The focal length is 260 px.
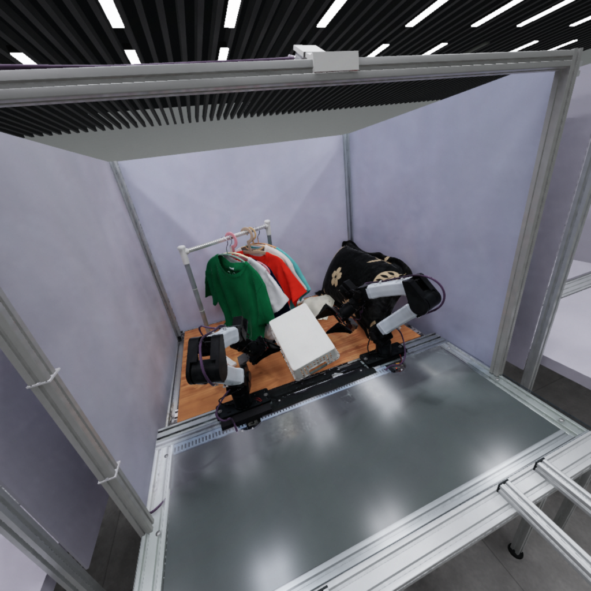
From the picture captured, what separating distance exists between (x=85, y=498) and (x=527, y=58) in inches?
59.40

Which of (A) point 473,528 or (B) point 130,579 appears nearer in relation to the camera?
(A) point 473,528

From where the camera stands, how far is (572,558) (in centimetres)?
50.9

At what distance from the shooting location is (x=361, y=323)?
4.332 ft

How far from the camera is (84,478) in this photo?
749mm

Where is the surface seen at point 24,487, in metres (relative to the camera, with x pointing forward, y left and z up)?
(0.564, 0.580, -0.412)

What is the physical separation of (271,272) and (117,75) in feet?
2.888

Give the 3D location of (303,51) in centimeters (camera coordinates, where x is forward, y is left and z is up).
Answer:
(47.6, -1.4, 44.1)

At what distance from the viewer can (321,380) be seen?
3.499 feet

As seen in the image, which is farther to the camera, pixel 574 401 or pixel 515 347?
pixel 574 401

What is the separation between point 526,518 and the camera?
58.3 centimetres

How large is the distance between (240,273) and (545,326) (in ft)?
3.975

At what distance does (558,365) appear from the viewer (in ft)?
3.239

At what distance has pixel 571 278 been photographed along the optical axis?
5.041ft

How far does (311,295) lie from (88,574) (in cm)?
150.5

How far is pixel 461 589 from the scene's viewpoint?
101.5 centimetres

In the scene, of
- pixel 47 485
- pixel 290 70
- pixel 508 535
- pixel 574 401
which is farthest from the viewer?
pixel 574 401
